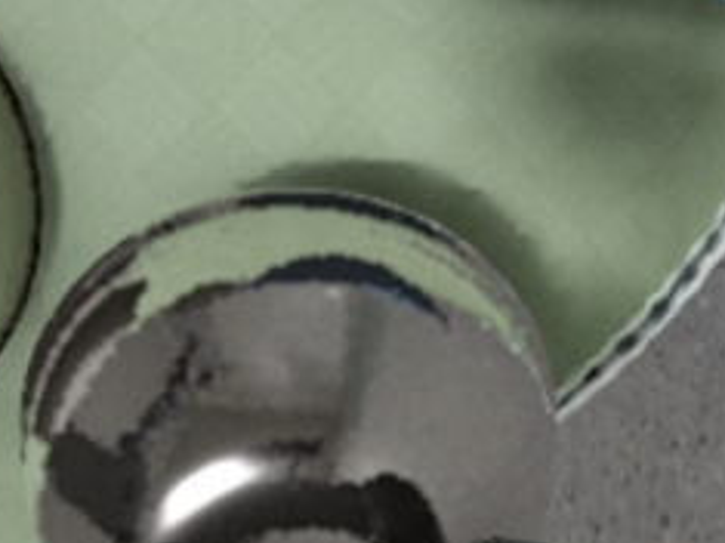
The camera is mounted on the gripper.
Given the point at x=4, y=131 and the steel bowl at x=303, y=374, return the one closer to the camera.
a: the point at x=4, y=131 b: the steel bowl at x=303, y=374

b

How far back is the point at x=461, y=257 relative to the point at x=165, y=365, as seen by the camera?
a: 3.4 centimeters b: 6.6 centimeters

a

Roughly how far is the steel bowl at x=303, y=374 from the point at x=319, y=455 in the actual scene?
a: 2.4 centimeters b: 1.2 centimeters

b

Next, the distance between the point at x=152, y=387 and the point at x=4, y=131.
a: 8.5 centimeters b: 59.5 centimeters c: 16.3 centimeters d: 31.1 centimeters

a

Report the depth value at the point at x=319, y=455.
a: 10.7 centimeters b: 22.1 centimeters

a

